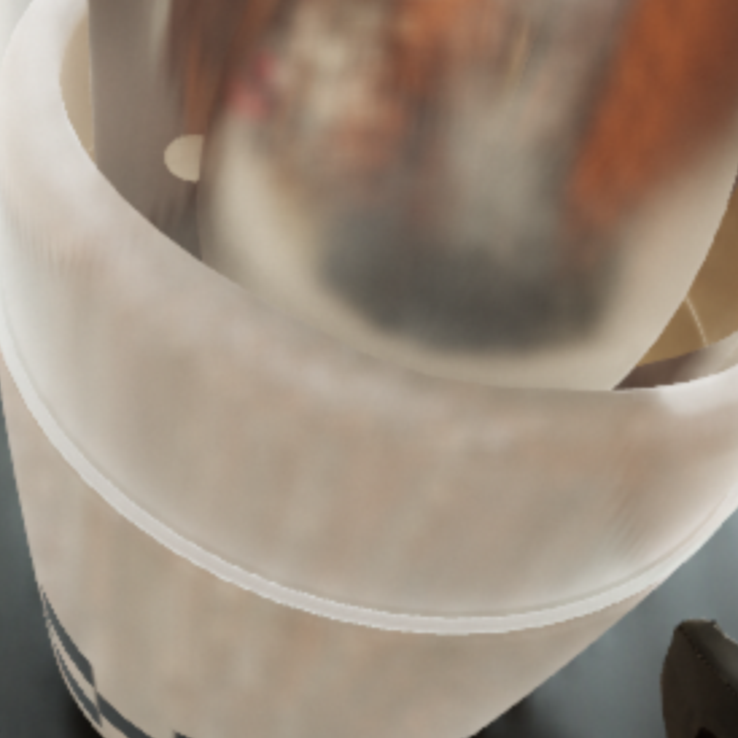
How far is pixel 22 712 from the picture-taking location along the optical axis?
168mm

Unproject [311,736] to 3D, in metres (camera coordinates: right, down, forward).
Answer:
(-0.007, 0.051, 0.104)

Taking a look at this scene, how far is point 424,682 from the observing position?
8.6 centimetres

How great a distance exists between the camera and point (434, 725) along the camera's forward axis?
105 millimetres

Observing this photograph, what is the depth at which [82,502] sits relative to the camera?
79 mm

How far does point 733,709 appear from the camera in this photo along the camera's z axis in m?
0.08

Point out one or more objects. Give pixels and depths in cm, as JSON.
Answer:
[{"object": "white cutlery container", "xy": [192, 688], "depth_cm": 10.0}]

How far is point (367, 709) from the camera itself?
0.09m

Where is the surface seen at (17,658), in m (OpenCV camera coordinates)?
(-0.082, 0.073, 0.176)

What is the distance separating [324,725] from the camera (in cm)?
10.0

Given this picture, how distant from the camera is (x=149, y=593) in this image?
8.4 cm
